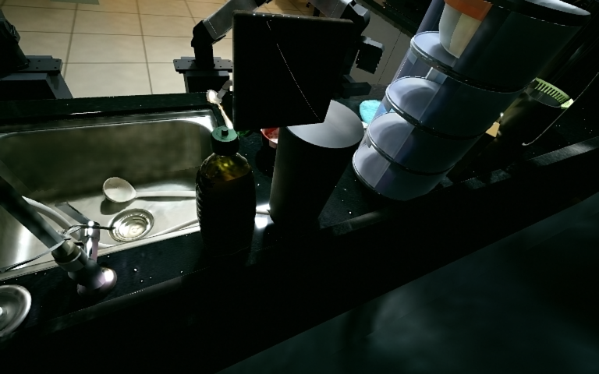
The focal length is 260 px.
The image puts the metal spoon at column 210, row 95 at a depth of 79 cm.
Along the camera's viewing axis, the white utensil at column 123, row 192 is 77 cm out.
The distance separating the metal spoon at column 210, row 95 and the white utensil at column 123, row 192 is roughly 39 cm.
